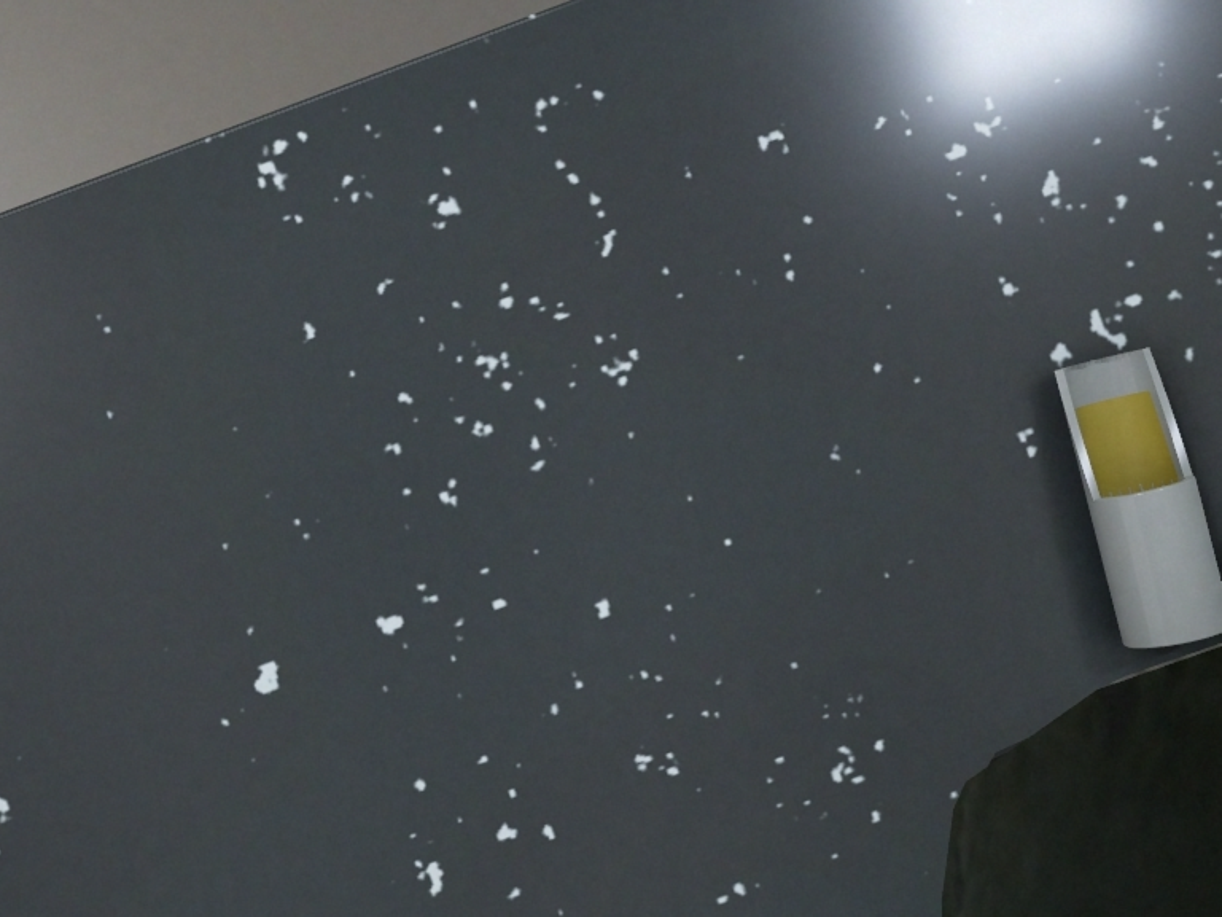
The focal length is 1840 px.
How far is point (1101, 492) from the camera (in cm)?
38.1
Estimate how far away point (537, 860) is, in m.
0.385
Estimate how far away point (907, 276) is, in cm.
38.6
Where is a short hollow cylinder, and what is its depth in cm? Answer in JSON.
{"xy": [1152, 510], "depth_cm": 36.5}
